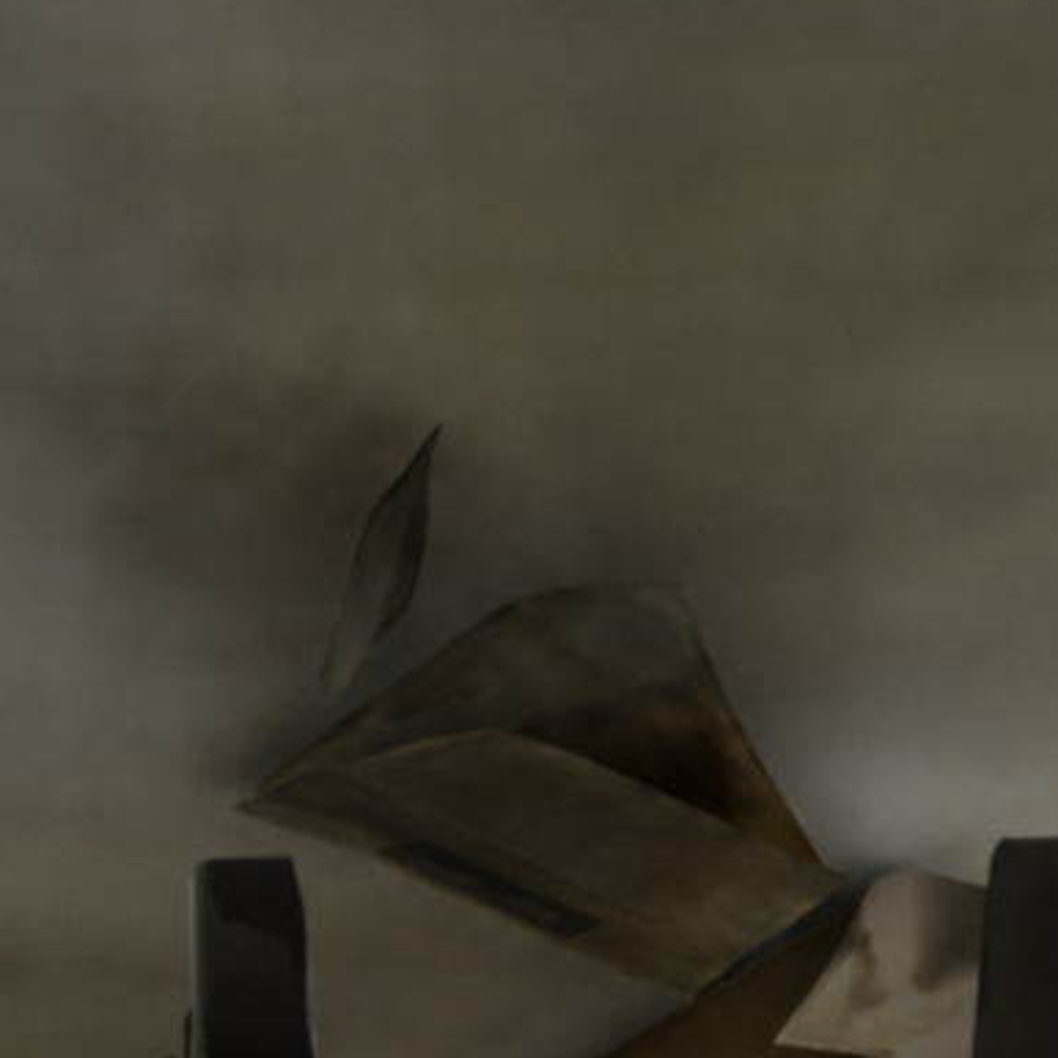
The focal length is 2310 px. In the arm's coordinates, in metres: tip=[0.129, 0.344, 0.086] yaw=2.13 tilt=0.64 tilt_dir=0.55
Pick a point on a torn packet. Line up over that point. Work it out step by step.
Torn packet: pixel (526, 795)
Going straight down, the gripper lands at: (585, 601)
Offset right in the image ≈ -0.004 m
Offset up in the image ≈ -0.013 m
Image right, in the arm's axes = (cos(yaw), sin(yaw)) = (cos(2.13), sin(2.13)) = (-0.531, 0.848)
Image up, in the arm's axes = (-sin(yaw), cos(yaw)) = (-0.848, -0.531)
Move = offset right × image right + offset up × image up = -0.004 × (-0.531, 0.848) + (-0.013) × (-0.848, -0.531) = (0.013, 0.004) m
New position = tip + move = (0.129, 0.344) + (0.013, 0.004) = (0.142, 0.348) m
Distance to move = √(0.013² + 0.004²) = 0.014 m
Lined up to begin with (within 0.02 m)? 0.014 < 0.02, so yes
